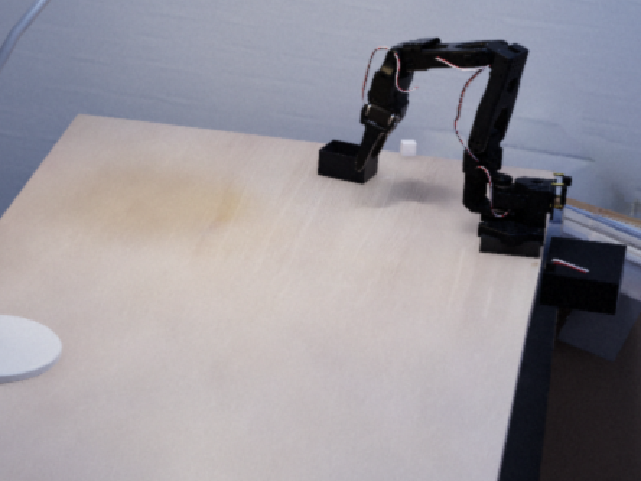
How far away does the surface at (586,74) sit from the point where this was shot? Use meters. Use a full sentence.
From where the picture was taken, the surface at (586,74) is about 3.48 meters away.
How far away does the surface at (146,61) sit from the point where this was shot? Use meters. Use a full sentence.
From where the picture was taken, the surface at (146,61) is about 3.60 meters away.
How far away does the surface at (123,379) sit from the point where this was shot? Use meters. Use a full sentence.
From where the picture was taken, the surface at (123,379) is about 2.80 meters away.
How far away does the surface at (166,205) sit from the point where this was shot? Use meters. Use a full sentence.
From where the picture was taken, the surface at (166,205) is about 3.28 meters away.
How far away does the surface at (474,400) sit from the point where this was shot? Use meters. Use a full sentence.
From where the picture was taken, the surface at (474,400) is about 2.80 meters away.
How far away does the surface at (269,18) sit from the point where this was shot? Use meters. Use a full sentence.
From where the picture was taken, the surface at (269,18) is about 3.54 meters away.
How far away from the viewer does the surface at (341,120) sit? Use meters. Use a full sentence.
The distance from the camera to the surface at (341,120) is 3.58 meters.
How much distance lies between the surface at (269,18) and the surface at (123,379), point to point? Use meters. Use a full sentence.
The 3D distance between the surface at (269,18) and the surface at (123,379) comes to 0.89 meters.
